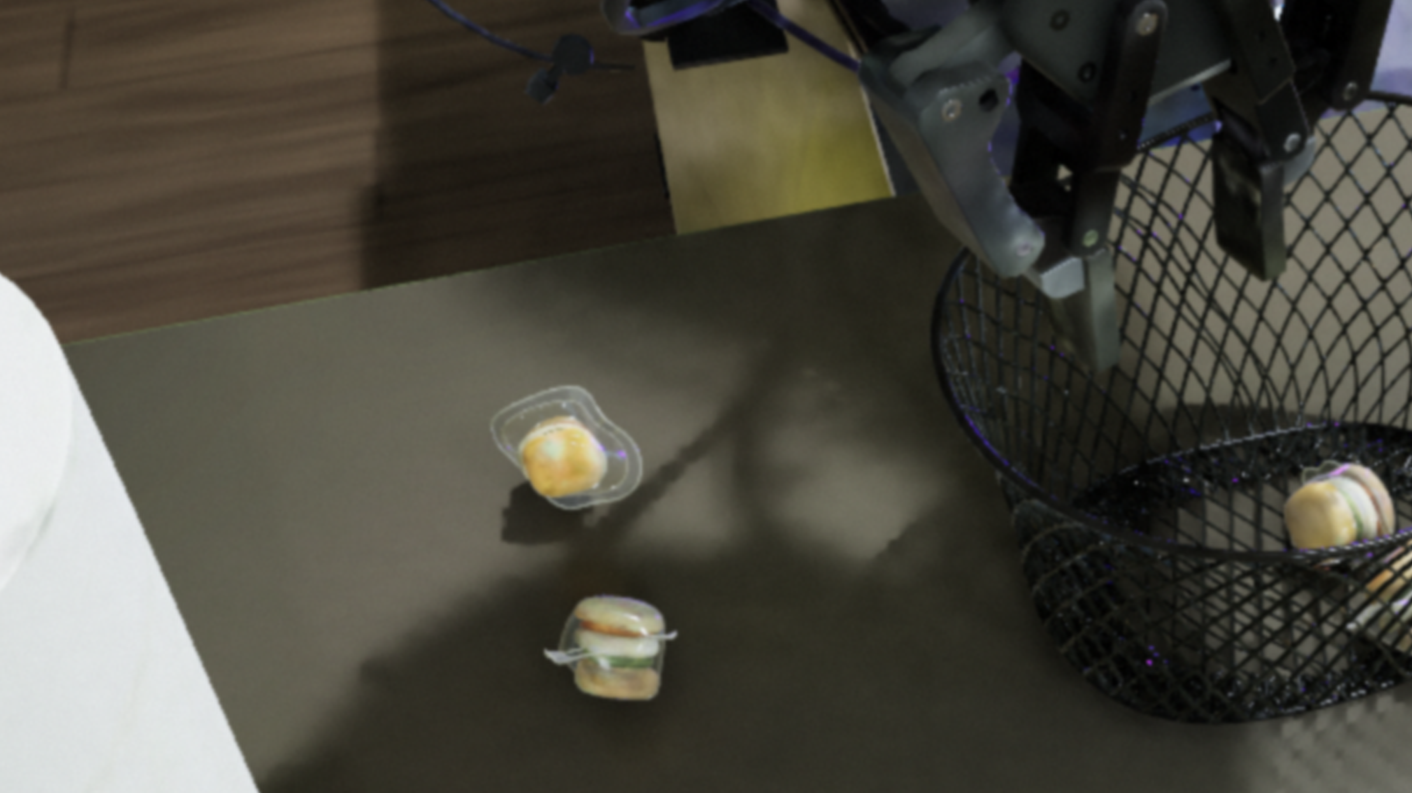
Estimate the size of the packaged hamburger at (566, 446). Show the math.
Physical size ≈ 4.3 cm
Endpoints: (522, 400), (616, 499)
Size in pixels = √((616 − 522)² + (499 − 400)²) = 137 px
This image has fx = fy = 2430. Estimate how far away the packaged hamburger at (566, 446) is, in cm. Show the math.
Depth = focal length × physical size ÷ size in pixels = 2430 × 4.3 ÷ 137 = 76.3 cm
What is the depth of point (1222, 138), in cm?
60.7
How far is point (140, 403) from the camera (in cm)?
81.0
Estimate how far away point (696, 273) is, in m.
0.85
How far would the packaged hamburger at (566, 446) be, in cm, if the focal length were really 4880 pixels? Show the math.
Depth = focal length × physical size ÷ size in pixels = 4880 × 4.3 ÷ 137 = 153.2 cm
